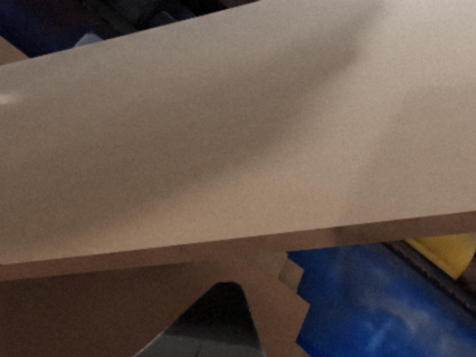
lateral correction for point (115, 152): Left by 1.0 inches.
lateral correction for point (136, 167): Left by 0.7 inches.
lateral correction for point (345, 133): Right by 0.8 inches.
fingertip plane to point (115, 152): 1.2 inches.
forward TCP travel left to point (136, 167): 0.6 inches.
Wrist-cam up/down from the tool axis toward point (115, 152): Up.
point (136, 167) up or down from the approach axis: Up.
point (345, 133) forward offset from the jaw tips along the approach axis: 0.2 inches.
